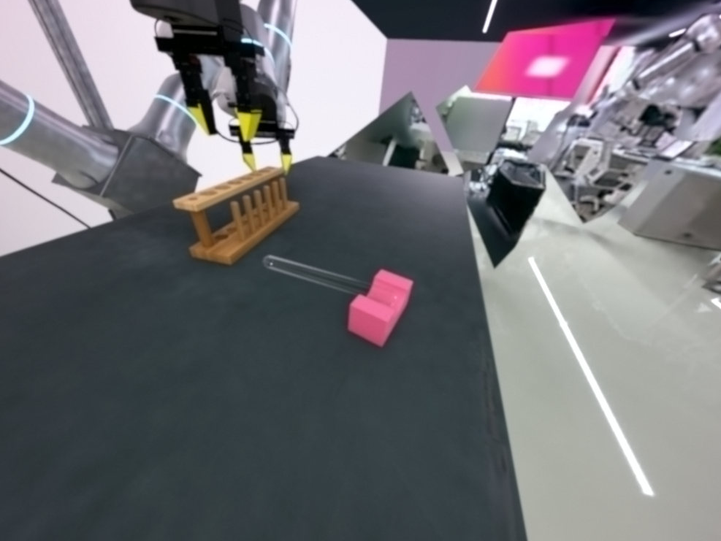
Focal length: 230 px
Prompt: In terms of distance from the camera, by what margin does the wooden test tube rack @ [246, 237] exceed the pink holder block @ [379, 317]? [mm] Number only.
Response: 150

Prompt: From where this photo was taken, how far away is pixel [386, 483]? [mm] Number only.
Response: 155

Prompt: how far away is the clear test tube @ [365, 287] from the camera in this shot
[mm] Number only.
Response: 265

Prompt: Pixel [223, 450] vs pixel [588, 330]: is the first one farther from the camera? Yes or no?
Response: no

